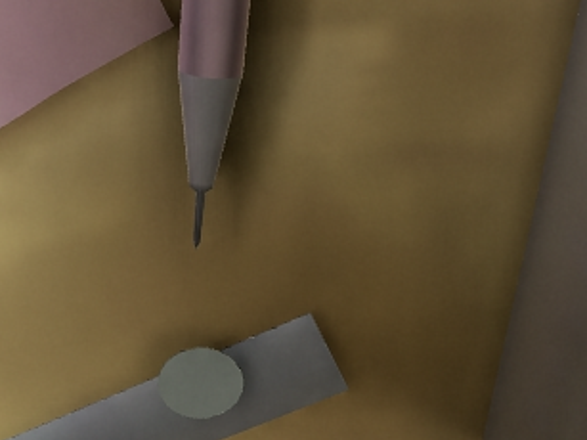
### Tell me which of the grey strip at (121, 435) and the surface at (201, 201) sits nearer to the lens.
In this photo, of the grey strip at (121, 435) and the surface at (201, 201), the one closer to the camera is the surface at (201, 201).

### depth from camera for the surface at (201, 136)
The distance between the camera and the surface at (201, 136) comes out to 11.6 centimetres.

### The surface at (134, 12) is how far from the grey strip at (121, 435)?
The vector from the grey strip at (121, 435) to the surface at (134, 12) has a length of 8.2 centimetres.

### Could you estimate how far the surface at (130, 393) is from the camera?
The surface at (130, 393) is at a depth of 14.3 centimetres.

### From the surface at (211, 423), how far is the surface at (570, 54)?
Taking depth into account, the surface at (211, 423) and the surface at (570, 54) are 9.1 centimetres apart.

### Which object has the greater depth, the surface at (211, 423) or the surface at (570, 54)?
Of the surface at (211, 423) and the surface at (570, 54), the one sitting further away is the surface at (211, 423).

